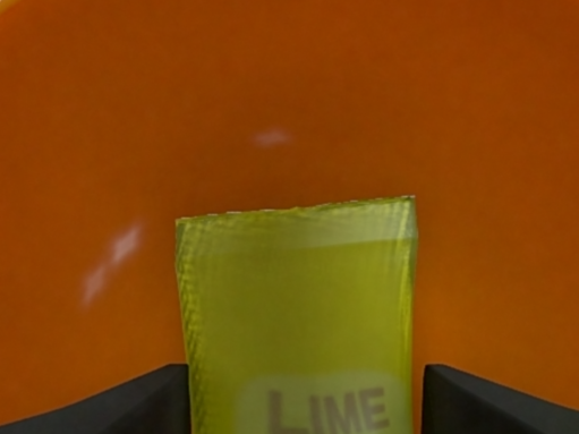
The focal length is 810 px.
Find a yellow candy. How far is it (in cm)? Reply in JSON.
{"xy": [333, 273], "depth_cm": 10.9}
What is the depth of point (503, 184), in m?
0.13
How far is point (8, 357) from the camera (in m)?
0.12
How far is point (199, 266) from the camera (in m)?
0.11
